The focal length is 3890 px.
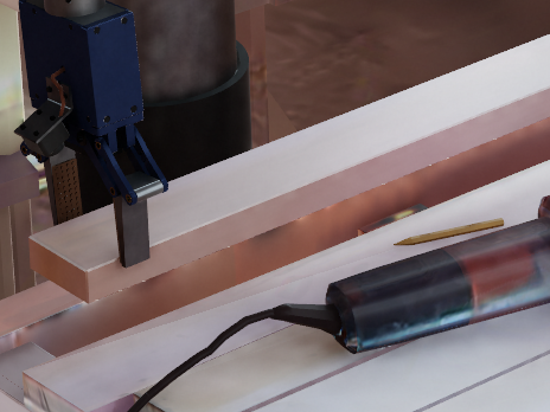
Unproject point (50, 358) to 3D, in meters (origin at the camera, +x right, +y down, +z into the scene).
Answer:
(-0.162, 0.110, 2.818)

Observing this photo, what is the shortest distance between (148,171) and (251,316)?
12.6 cm

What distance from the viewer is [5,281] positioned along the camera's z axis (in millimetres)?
4305

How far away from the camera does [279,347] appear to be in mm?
2767

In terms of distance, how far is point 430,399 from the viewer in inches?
106.32

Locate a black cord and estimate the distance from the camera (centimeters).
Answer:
[307,317], 273.1 centimeters

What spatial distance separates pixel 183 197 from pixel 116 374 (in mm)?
145

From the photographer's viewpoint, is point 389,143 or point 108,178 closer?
point 108,178

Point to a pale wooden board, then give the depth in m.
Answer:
[469,117], 2.901 m

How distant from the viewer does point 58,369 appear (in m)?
2.745

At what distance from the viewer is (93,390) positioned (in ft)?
8.927

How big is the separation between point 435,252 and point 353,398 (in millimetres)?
136

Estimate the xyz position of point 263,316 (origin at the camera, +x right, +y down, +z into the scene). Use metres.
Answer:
(-0.008, 0.077, 2.720)

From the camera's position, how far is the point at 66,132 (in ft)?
8.816

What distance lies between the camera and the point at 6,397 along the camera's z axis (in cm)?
277.9

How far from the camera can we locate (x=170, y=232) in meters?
2.750

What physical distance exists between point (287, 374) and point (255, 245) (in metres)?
0.246
